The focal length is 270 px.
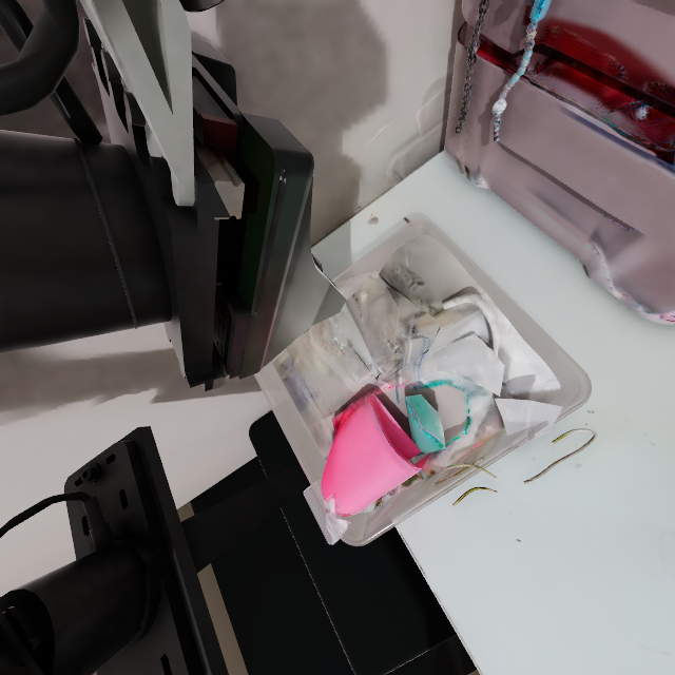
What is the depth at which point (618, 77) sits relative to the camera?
4.33 inches

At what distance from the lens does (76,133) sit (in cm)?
7.1

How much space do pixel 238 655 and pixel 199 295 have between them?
1542mm

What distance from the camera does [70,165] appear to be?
6.6 centimetres

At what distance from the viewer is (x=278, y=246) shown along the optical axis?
0.261 feet

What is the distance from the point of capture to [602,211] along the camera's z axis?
0.15 metres

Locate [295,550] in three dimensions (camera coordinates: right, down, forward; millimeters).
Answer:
(-158, 807, 1035)

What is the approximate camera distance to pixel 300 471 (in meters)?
0.47

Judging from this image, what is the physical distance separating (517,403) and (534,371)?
2.5cm

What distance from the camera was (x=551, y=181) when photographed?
0.16m

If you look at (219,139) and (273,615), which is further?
(273,615)

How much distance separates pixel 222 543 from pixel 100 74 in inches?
13.06

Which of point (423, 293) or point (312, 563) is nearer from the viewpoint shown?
point (423, 293)

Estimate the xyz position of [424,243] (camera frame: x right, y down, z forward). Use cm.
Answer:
(5.9, -6.4, 18.4)

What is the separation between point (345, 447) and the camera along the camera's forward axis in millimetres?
160

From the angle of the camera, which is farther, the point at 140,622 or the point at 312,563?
the point at 312,563

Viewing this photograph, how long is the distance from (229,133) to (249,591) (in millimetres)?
1448
